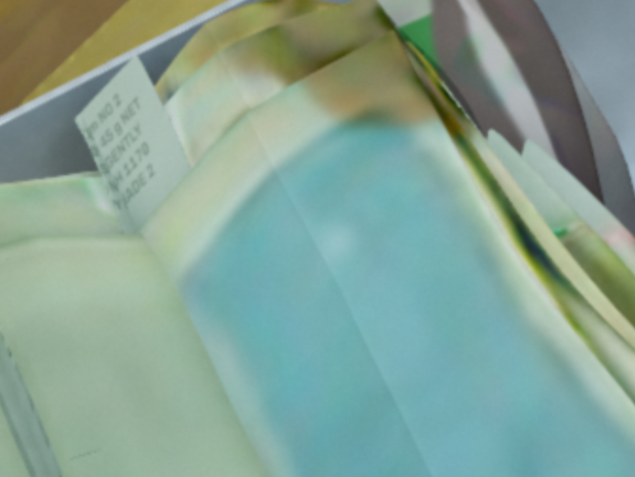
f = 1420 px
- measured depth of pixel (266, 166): 22.1 centimeters
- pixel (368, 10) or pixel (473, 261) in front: Pixel (473, 261)
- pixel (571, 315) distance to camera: 19.2 centimeters
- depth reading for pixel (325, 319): 20.4 centimeters
